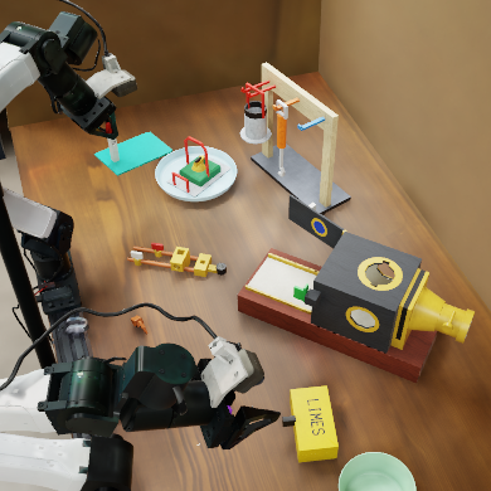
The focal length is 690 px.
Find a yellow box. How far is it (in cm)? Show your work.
Position in the image: (310, 441)
Opposite edges: (301, 387), (315, 460)
Span in pixels = √((315 − 301)² + (460 − 387)²) = 74 px
True span ≈ 12.4 cm
Depth = focal length × true span ÷ span in pixels = 690 × 12.4 ÷ 74 = 115.6 cm
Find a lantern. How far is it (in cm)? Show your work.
Position in the image: (363, 321)
Opposite edges: (268, 253), (435, 339)
Span in pixels = √((435 − 268)² + (339 − 253)²) = 188 px
True span ≈ 36.7 cm
Depth = focal length × true span ÷ span in pixels = 690 × 36.7 ÷ 188 = 134.7 cm
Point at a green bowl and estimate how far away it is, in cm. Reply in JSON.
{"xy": [361, 482], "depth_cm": 111.2}
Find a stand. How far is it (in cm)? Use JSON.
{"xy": [309, 183], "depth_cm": 159.1}
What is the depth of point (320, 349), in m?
1.29
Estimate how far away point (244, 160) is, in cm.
165.3
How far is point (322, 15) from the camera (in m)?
1.80
